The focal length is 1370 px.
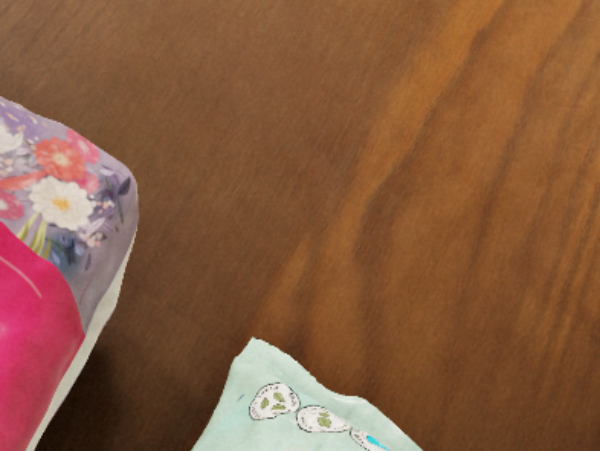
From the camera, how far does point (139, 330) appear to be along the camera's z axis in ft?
1.25

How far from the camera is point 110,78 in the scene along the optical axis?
0.42 m

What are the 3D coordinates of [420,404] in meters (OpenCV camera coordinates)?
(0.035, 0.053, 0.406)

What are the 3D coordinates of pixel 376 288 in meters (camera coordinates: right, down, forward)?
(0.023, 0.019, 0.422)

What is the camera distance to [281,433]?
0.34 meters

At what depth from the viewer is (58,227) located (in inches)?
12.51

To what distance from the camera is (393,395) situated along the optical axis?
404mm

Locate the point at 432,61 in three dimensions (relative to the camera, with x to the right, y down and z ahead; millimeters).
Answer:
(47, -58, 483)

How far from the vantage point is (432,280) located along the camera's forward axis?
0.43m

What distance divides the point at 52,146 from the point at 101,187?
1.6cm

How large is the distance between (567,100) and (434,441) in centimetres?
15.7

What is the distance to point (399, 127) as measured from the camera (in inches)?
18.11

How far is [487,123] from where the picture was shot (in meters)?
0.48

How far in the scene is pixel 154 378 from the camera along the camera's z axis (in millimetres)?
376
